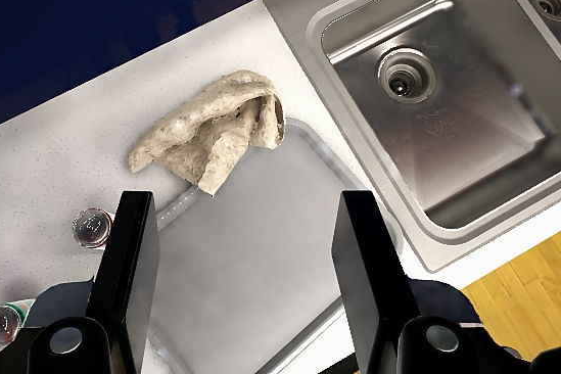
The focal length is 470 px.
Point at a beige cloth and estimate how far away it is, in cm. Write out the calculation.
Location: (196, 148)
Edge pixels: (171, 170), (275, 88)
Size in pixels = sqrt((275 - 171)**2 + (170 - 88)**2) = 132 px
Actual size ~ 21.2 cm
Distance = focal length * actual size / size in pixels = 470 * 21.2 / 132 = 75.5 cm
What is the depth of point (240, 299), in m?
0.736
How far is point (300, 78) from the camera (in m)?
0.814
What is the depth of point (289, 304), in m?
0.735
